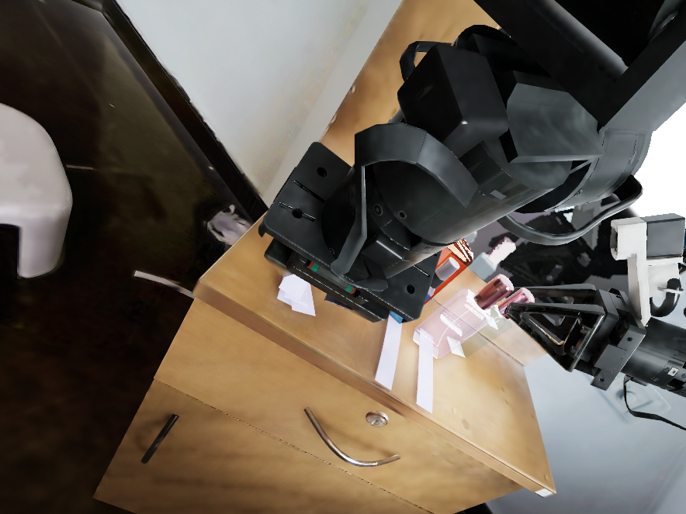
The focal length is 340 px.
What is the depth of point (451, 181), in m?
0.10
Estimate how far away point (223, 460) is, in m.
0.42
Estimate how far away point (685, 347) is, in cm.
28.8
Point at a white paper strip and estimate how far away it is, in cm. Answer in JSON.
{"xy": [389, 346], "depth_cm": 31.3}
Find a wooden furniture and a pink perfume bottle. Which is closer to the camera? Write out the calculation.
Wooden furniture: pixel (329, 508), depth ≈ 46.9 cm
Pink perfume bottle: pixel (431, 335), depth ≈ 33.3 cm
Depths: 33.3 < 46.9
Answer: pink perfume bottle
